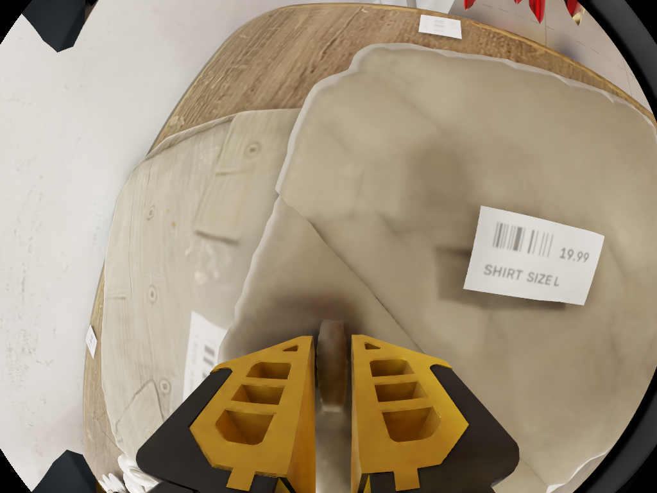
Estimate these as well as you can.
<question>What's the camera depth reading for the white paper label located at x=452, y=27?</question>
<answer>16.4 cm, roughly.</answer>
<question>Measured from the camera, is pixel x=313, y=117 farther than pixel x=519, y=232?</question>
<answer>Yes.</answer>
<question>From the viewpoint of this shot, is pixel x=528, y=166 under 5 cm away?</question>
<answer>No.</answer>
